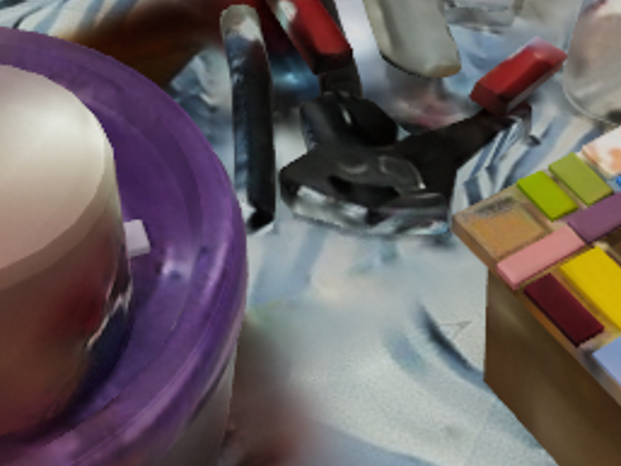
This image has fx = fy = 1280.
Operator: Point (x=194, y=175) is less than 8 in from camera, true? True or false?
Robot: False.
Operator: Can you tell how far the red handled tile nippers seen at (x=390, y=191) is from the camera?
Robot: The z-distance from the camera to the red handled tile nippers seen at (x=390, y=191) is 19 in.
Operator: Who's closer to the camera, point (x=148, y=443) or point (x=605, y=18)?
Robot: From the camera's viewpoint, the closer of point (x=148, y=443) and point (x=605, y=18) is point (x=148, y=443).
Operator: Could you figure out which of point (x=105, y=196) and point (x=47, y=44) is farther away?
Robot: Given point (x=105, y=196) and point (x=47, y=44), the farther one from the lens is point (x=47, y=44).
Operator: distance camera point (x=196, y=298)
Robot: In camera coordinates, point (x=196, y=298) has a depth of 15 in.
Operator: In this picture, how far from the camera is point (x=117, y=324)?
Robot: From the viewpoint of this photo, point (x=117, y=324) is 14 in away.
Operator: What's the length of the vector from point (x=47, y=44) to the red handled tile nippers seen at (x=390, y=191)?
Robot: Measured point to point, point (x=47, y=44) and the red handled tile nippers seen at (x=390, y=191) are 5 in apart.
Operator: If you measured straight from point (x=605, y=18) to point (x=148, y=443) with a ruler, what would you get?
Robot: The direct distance between point (x=605, y=18) and point (x=148, y=443) works out to 10 in.
